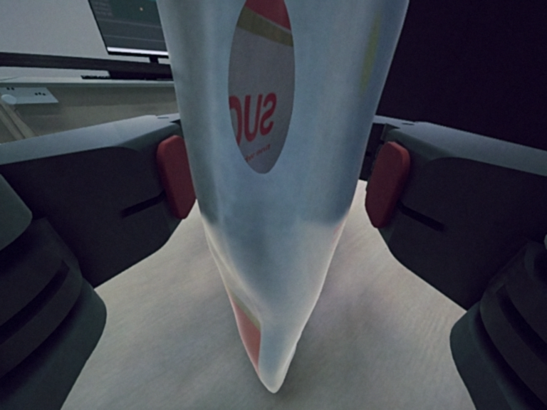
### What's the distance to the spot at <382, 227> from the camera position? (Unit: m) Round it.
About 0.08 m

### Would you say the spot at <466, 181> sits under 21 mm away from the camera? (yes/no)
No

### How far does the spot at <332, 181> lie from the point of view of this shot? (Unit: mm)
About 30 mm

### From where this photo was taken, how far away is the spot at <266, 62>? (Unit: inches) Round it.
About 3 in

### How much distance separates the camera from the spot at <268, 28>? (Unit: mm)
About 77 mm

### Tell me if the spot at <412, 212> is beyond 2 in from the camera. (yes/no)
Yes

